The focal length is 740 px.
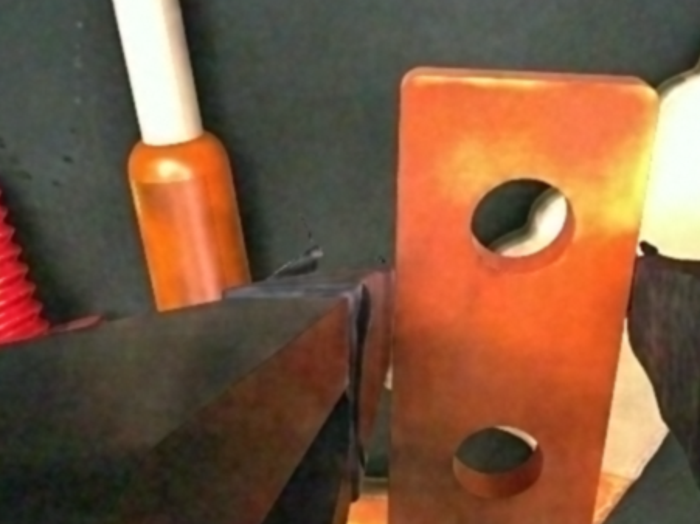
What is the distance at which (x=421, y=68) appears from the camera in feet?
0.277

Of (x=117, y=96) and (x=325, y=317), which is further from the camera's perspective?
(x=117, y=96)

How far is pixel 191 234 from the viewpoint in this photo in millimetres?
146

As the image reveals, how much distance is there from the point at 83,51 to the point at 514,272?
10.4 centimetres

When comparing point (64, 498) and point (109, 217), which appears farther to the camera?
point (109, 217)

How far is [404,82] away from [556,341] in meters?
0.039

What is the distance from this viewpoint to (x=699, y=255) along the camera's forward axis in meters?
0.156

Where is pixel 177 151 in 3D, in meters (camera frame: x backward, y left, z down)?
(-0.141, 0.032, -0.021)

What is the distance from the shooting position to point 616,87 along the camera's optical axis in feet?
0.263

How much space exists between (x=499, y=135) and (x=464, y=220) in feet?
0.037

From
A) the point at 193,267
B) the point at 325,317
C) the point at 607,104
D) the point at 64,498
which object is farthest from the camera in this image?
the point at 193,267

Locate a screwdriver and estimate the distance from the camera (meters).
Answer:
(200, 265), 0.149 meters

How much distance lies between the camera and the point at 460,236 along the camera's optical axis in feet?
0.295

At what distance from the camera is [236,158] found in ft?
0.523

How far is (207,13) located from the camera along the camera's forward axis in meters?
0.146

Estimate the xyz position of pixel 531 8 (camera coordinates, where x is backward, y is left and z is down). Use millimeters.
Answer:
(-142, -36, -51)

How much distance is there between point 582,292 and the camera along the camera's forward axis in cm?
9.2

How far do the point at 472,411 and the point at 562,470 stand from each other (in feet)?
0.054
